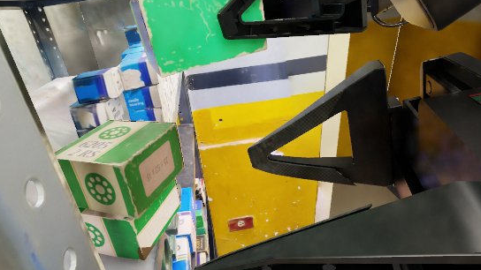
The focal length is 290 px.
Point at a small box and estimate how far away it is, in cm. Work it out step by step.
Location: (137, 101)
Edges: (126, 103), (163, 92)
Apparent size = sqrt((163 - 126)**2 + (103 - 92)**2) = 39 px
Real size ~ 4.8 cm
Distance = focal length * real size / apparent size = 290 * 4.8 / 39 = 35.7 cm
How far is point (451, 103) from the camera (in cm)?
8.3
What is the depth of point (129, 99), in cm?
34.4
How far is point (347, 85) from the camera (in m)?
0.15
